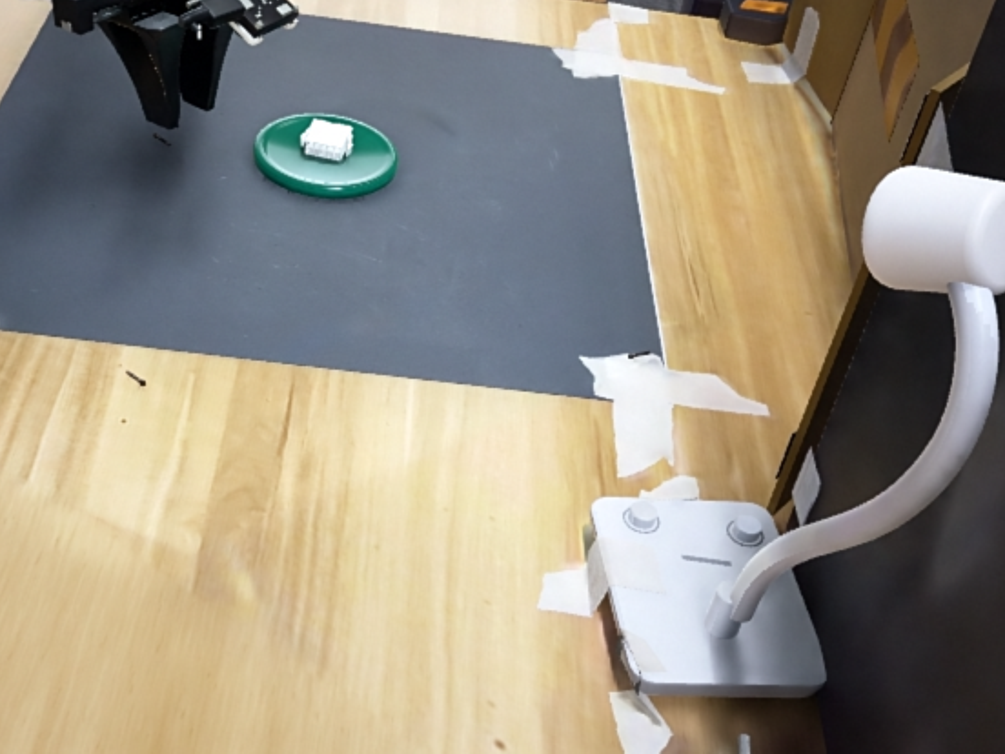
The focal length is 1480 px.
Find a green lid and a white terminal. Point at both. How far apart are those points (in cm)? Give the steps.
Green lid: at (345, 175), depth: about 88.4 cm
White terminal: at (332, 137), depth: about 89.4 cm
Gap in the image plane: about 2.6 cm
Depth gap = 89.4 - 88.4 = 1.0 cm
Distance = sqrt(gap in the image plane^2 + depth gap^2) = sqrt(2.6^2 + 1.0^2) = 2.8 cm
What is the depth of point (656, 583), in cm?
63.7
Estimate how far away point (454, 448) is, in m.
0.71
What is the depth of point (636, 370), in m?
0.78
